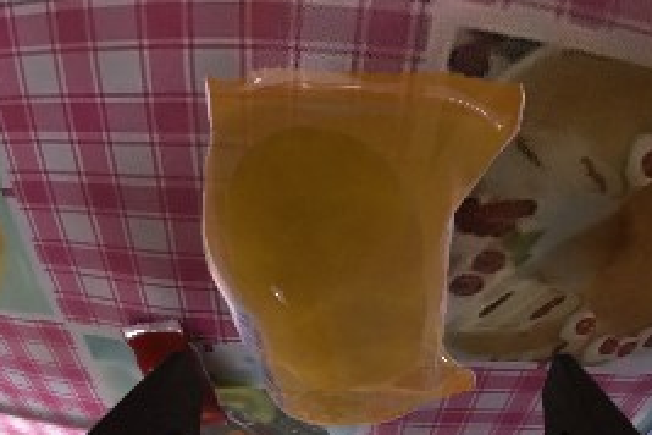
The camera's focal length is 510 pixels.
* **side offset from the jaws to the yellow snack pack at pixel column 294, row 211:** 1 centimetre left
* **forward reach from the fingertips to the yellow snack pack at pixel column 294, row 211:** 1 centimetre
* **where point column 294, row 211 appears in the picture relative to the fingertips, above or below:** above
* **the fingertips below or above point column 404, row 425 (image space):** above
